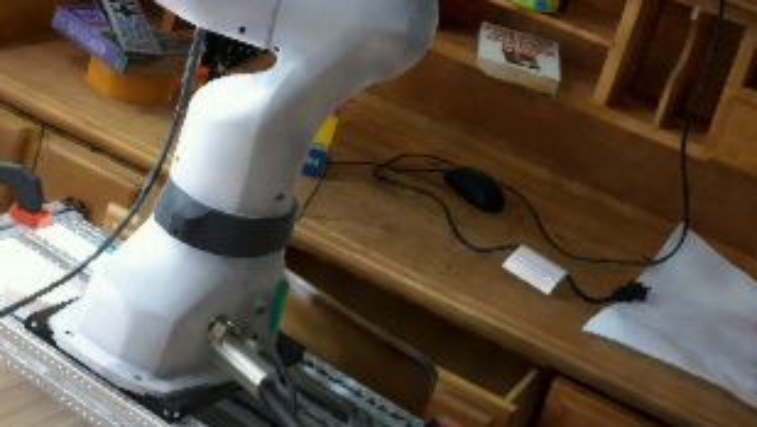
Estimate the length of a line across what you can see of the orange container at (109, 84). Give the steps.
Real size ≈ 11.5 cm
Edges: (85, 74), (171, 94)
Size in pixels = √((171 − 85)² + (94 − 74)²) = 88 px
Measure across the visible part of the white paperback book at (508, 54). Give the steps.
Real size ≈ 10.5 cm
Edges: (478, 46), (558, 69)
Size in pixels = √((558 − 478)² + (69 − 46)²) = 83 px
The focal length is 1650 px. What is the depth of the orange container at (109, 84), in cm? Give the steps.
Depth = focal length × real size / size in pixels = 1650 × 11.5 / 88 = 215.6 cm
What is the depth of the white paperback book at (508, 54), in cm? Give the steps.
Depth = focal length × real size / size in pixels = 1650 × 10.5 / 83 = 208.7 cm
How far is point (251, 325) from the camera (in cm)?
146.3
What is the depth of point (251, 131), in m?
1.41
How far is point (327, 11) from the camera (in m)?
1.37
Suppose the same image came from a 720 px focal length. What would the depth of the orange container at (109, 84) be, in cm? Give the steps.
Depth = focal length × real size / size in pixels = 720 × 11.5 / 88 = 94.1 cm
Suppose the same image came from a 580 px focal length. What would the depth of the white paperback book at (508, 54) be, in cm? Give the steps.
Depth = focal length × real size / size in pixels = 580 × 10.5 / 83 = 73.4 cm
